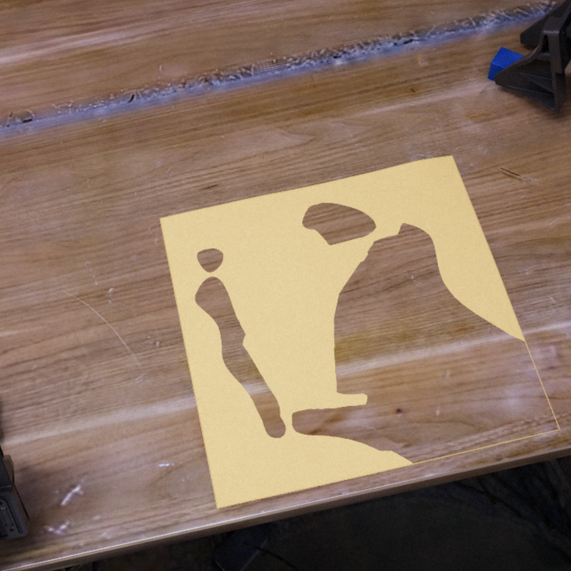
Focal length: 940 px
farther from camera (the surface at x=336, y=312 vs the surface at x=524, y=26): surface at x=524, y=26
closest between the pale yellow sheet at x=275, y=268 and the surface at x=2, y=479: surface at x=2, y=479
the surface at x=54, y=120 distance to camera (mm): 1002
the pale yellow sheet at x=275, y=268 / the surface at x=105, y=13 distance (mm): 390
camera range to the surface at x=105, y=13 (mm): 1073
the surface at x=248, y=296 z distance from camera (mm): 891
distance from camera to the surface at x=394, y=309 (mm): 878
